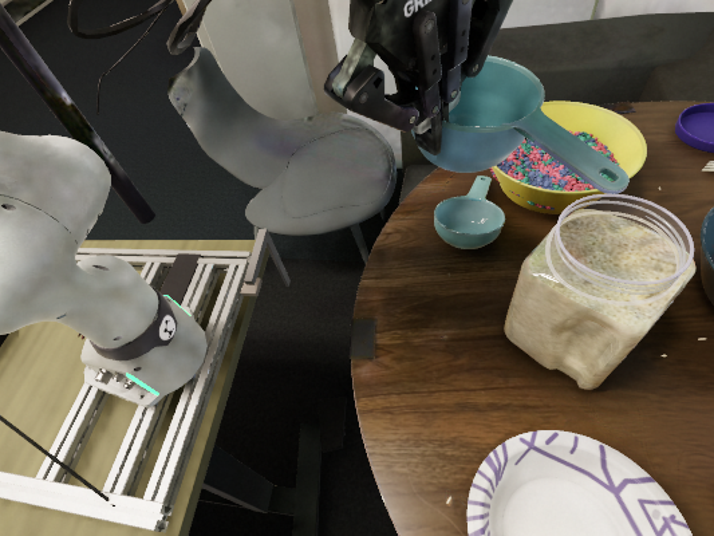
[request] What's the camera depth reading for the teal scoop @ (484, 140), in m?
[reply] 0.28
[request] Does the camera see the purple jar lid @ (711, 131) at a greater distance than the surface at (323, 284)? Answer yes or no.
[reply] no
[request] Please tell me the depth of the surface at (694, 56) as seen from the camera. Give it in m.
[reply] 1.27
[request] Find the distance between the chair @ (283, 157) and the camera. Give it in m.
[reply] 1.70
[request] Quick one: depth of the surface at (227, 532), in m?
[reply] 1.31
